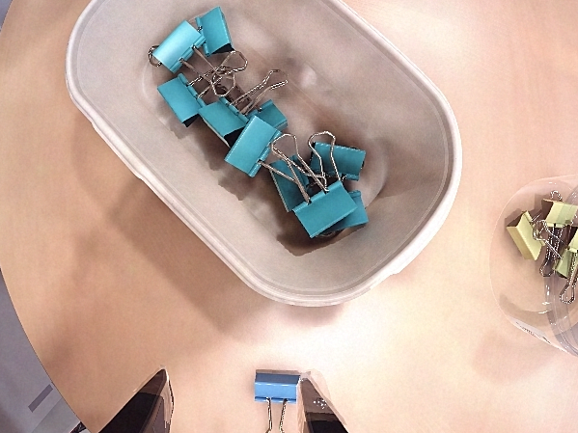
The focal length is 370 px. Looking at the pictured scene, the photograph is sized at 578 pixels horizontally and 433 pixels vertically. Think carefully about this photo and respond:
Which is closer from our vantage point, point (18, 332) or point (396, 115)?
point (396, 115)

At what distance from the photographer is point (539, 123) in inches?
7.69

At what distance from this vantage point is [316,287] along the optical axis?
0.148 meters

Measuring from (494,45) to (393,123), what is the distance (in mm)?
104

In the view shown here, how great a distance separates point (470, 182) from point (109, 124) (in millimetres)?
189

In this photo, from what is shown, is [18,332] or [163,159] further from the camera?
[18,332]

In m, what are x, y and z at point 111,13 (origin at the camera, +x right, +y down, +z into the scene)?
(-0.089, -0.103, 0.152)

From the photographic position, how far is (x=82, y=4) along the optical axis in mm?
193

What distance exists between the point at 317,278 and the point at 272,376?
0.242 ft

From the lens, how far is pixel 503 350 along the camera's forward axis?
0.196 m

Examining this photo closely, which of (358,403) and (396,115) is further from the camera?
(358,403)

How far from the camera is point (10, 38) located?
0.634 feet

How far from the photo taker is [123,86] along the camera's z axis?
177 millimetres

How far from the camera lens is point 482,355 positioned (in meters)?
0.196

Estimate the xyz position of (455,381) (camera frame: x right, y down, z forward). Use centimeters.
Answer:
(10.3, 10.0, 19.5)

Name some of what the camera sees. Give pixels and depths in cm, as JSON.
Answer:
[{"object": "blue binder clip", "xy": [289, 384], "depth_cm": 18.3}]

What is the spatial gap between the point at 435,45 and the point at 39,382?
0.718 m

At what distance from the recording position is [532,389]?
19.6 centimetres
